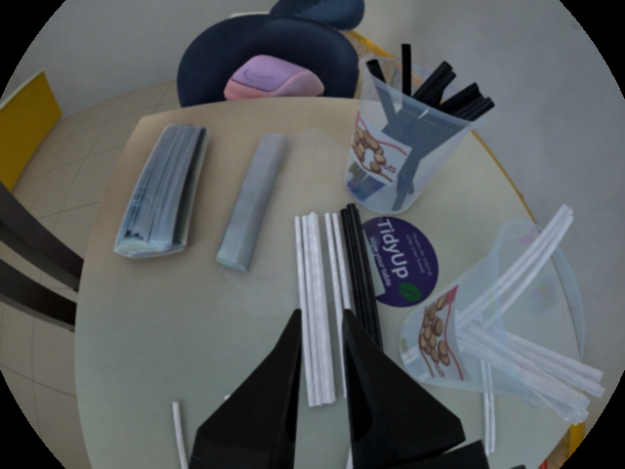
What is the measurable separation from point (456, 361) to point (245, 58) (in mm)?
802

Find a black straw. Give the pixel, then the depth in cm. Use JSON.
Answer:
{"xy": [354, 235], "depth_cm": 25.0}

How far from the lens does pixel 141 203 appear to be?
0.22m

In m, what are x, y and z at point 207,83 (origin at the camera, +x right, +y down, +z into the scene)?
(-0.333, -0.478, 0.584)

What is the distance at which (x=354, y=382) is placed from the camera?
88mm

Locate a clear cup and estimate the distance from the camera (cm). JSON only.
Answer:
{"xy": [397, 126], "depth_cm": 18.0}

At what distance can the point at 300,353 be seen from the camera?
9.7cm

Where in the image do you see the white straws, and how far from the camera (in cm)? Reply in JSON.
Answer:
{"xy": [545, 352], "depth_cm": 7.9}

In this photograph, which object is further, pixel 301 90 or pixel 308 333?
pixel 301 90

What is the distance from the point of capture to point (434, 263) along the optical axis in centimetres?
26.6

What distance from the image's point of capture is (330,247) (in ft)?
0.84

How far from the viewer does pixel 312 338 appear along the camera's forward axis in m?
0.20

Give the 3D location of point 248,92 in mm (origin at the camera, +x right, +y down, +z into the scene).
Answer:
(-149, -330, 462)

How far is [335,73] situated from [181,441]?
0.92m

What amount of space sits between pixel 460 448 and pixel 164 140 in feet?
1.30

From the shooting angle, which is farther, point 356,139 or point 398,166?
point 356,139

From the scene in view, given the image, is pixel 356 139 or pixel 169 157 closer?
pixel 356 139

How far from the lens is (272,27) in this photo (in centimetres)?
48.6

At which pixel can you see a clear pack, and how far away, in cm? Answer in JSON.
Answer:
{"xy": [287, 179], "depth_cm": 30.4}

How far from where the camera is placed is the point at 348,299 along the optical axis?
8.93 inches

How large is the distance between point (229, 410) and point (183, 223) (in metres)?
0.23
